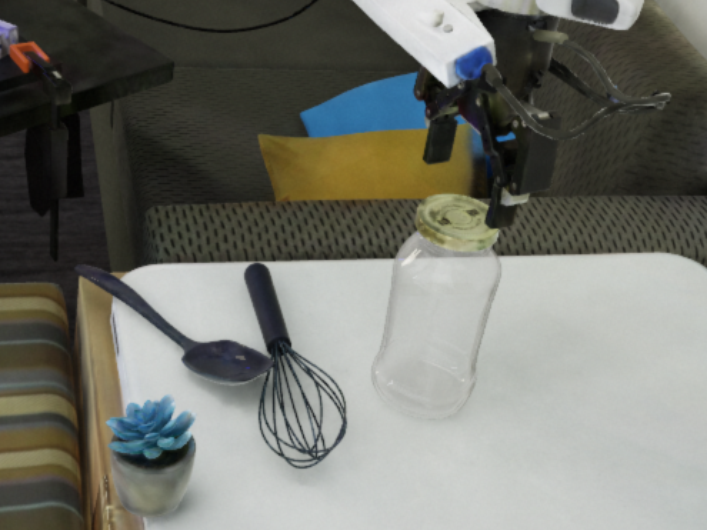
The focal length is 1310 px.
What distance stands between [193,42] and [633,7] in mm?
1338

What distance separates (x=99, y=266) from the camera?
2.336 meters

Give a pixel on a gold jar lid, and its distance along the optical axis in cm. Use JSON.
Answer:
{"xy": [466, 230], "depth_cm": 100.0}

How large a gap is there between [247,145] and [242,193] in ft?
0.423

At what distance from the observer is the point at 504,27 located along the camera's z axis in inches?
34.72

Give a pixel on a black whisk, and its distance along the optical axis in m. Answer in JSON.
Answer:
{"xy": [273, 327], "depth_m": 1.109}

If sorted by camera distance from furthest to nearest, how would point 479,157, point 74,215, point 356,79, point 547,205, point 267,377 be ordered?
1. point 74,215
2. point 356,79
3. point 479,157
4. point 547,205
5. point 267,377

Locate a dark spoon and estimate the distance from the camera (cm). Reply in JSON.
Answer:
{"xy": [216, 363], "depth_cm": 109.8}

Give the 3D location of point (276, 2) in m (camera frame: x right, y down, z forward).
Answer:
(-0.134, -0.455, 2.273)

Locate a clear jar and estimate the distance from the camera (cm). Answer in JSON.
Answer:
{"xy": [419, 367], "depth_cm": 105.3}

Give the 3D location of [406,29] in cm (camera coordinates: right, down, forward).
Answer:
(3.4, -15.1, 84.2)

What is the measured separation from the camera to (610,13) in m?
0.858

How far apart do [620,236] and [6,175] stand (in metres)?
1.453

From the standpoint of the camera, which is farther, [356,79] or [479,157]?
[356,79]

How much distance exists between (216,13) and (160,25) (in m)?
0.110

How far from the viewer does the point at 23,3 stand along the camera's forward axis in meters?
1.477

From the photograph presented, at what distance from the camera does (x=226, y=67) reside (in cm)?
206.0

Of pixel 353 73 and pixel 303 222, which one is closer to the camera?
pixel 303 222

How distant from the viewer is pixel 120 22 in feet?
6.974

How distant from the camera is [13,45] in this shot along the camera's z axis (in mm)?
1338

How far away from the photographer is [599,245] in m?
1.437

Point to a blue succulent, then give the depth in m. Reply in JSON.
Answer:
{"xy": [164, 446], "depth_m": 0.913}
